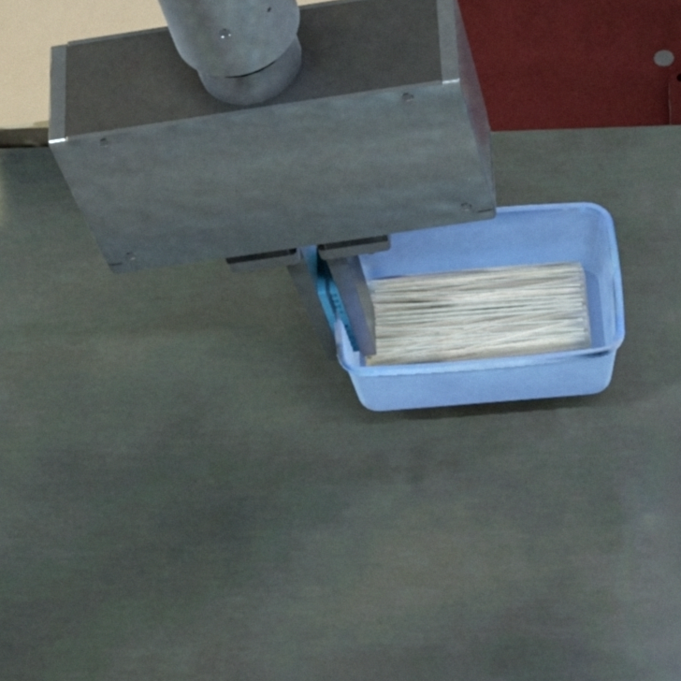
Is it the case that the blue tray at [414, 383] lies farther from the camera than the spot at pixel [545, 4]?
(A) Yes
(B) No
(B) No
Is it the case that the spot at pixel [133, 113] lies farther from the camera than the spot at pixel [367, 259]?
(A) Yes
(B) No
(B) No
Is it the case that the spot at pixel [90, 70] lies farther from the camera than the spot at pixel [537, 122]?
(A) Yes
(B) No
(B) No
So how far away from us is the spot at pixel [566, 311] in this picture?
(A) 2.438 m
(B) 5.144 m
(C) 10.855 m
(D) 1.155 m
(D) 1.155 m
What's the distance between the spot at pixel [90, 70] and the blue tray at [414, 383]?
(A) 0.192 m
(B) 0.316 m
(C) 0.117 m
(A) 0.192 m
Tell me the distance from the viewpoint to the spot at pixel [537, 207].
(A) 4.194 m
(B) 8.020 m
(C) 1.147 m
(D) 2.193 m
(C) 1.147 m
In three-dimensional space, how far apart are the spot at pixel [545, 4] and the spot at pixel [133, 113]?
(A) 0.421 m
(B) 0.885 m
(B) 0.885 m
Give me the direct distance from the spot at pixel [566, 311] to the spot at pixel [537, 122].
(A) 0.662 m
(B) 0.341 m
(A) 0.662 m
